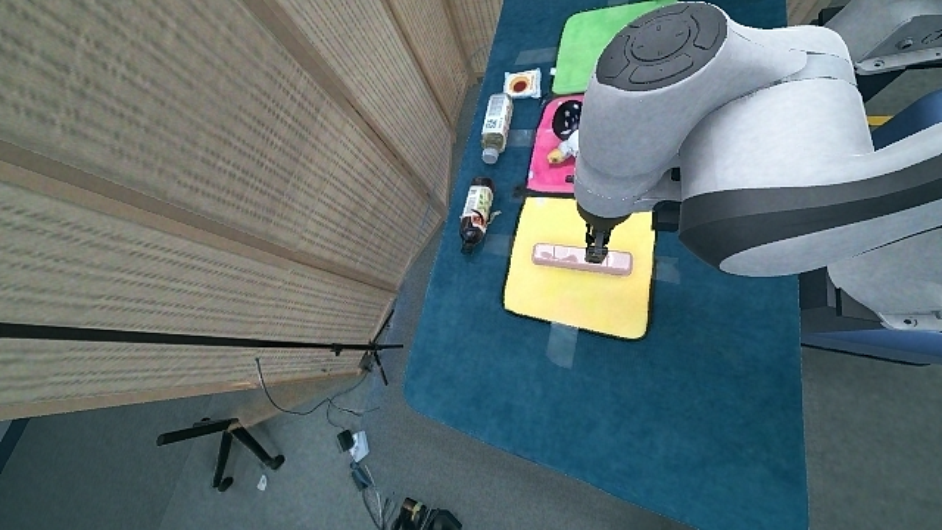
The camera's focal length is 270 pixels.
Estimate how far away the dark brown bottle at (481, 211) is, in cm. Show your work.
Real size ≈ 16.9 cm
Endpoints: (470, 245), (491, 181)
Size in the image = √((491 - 470)² + (245 - 181)²) = 67 px
Depth = focal length × real size / size in the image = 270 × 16.9 / 67 = 68.1 cm
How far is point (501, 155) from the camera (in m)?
0.737
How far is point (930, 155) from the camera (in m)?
0.123
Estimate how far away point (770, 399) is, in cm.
44.6
